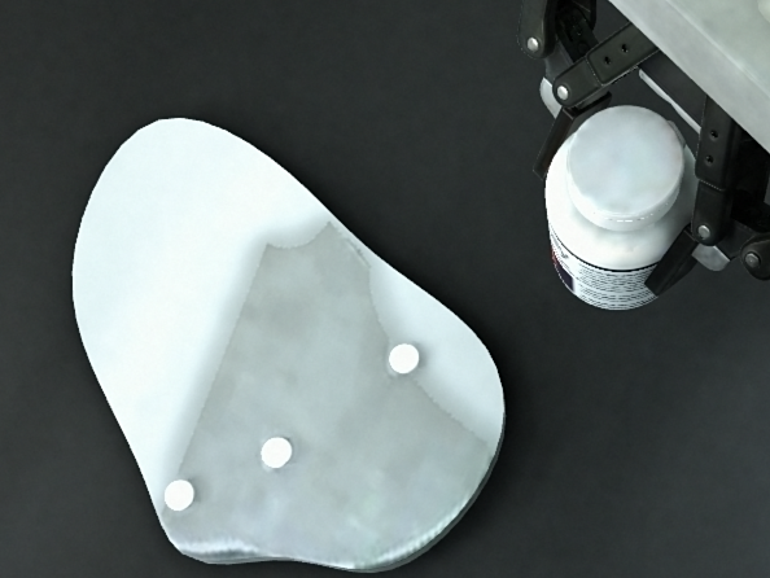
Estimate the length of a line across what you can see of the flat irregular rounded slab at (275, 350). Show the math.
Real size ≈ 15.3 cm
Opposite edges: (150, 497), (365, 245)
Size in pixels = √((365 − 150)² + (497 − 245)²) = 331 px
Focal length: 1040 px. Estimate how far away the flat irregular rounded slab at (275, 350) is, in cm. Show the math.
Distance = focal length × real size ÷ size in pixels = 1040 × 15.3 ÷ 331 = 48.1 cm
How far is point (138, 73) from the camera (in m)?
0.556
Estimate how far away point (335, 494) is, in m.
0.464
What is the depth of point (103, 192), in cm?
52.1
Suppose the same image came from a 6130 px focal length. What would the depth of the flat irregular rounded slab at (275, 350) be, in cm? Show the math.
Distance = focal length × real size ÷ size in pixels = 6130 × 15.3 ÷ 331 = 283.4 cm
